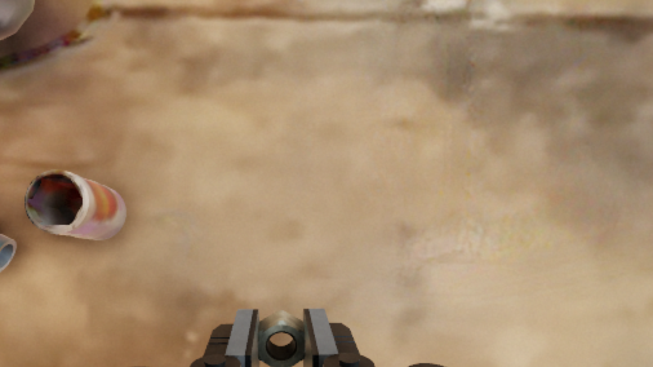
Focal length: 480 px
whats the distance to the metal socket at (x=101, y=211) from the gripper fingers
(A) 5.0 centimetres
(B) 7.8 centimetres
(B) 7.8 centimetres
